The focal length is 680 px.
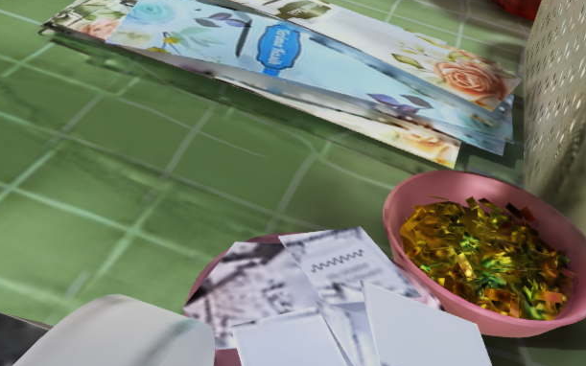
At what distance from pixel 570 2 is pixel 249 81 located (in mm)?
164

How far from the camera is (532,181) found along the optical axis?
305 millimetres

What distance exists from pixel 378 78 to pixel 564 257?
13.4 centimetres

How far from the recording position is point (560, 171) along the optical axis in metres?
0.274

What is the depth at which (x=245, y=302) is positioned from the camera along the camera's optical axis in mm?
192

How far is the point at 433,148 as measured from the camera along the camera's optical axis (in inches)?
12.67

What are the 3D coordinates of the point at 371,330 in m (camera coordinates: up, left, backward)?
(-0.040, -0.021, -0.184)

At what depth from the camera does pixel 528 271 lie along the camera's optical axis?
0.239 m

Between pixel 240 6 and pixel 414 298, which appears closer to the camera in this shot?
pixel 414 298

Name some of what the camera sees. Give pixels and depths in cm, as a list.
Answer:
- gold confetti (414,237): 25.6 cm
- white paper slip (401,329): 19.0 cm

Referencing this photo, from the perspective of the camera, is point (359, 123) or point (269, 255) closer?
point (269, 255)

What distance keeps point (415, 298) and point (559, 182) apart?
9.7 centimetres

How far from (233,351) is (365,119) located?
0.156m

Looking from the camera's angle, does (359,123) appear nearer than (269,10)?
Yes

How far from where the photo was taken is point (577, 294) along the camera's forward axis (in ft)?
0.800

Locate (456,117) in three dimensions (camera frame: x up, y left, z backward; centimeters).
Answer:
(3.2, -7.9, -33.4)

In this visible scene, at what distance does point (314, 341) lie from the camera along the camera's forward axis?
18.1cm

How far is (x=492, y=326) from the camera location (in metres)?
0.220
